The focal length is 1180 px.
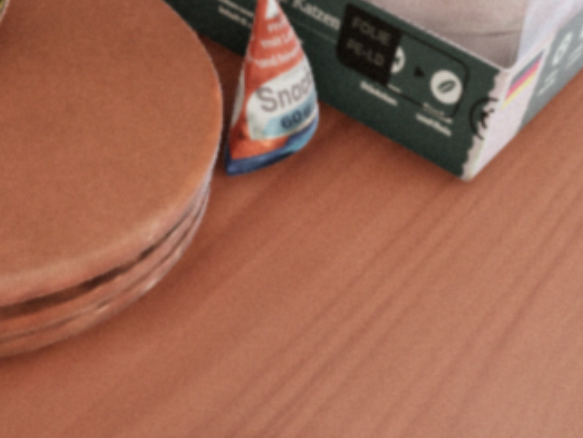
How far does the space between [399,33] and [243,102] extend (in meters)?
0.06

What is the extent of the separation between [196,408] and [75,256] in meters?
0.06

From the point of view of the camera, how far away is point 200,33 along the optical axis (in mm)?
474

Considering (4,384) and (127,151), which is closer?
(4,384)

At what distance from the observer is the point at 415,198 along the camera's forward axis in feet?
1.39

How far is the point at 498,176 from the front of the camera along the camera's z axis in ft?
1.45

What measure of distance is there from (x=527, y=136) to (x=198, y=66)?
13.8 cm

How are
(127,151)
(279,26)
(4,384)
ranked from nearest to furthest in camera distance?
(4,384) < (127,151) < (279,26)

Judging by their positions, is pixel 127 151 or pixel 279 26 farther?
pixel 279 26

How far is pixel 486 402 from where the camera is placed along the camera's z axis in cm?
36.0

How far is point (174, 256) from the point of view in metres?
0.37

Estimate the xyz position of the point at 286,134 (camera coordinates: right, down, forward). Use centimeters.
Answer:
(-0.2, -3.0, 41.9)

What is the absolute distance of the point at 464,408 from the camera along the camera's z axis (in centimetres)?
35.7

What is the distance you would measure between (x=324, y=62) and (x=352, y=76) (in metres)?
0.01

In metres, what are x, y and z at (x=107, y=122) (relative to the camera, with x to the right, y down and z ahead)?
(-0.059, -0.031, 0.375)

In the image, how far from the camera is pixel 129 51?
1.327ft

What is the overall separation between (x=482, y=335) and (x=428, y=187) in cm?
7.0

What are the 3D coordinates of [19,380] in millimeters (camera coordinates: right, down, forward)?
(-78, 46, 334)

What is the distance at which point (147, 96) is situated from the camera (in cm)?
38.8

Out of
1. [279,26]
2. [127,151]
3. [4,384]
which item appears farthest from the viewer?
[279,26]

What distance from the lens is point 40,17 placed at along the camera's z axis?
41.0 cm

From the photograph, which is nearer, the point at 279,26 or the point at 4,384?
the point at 4,384

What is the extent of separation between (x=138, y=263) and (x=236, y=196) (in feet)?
0.22
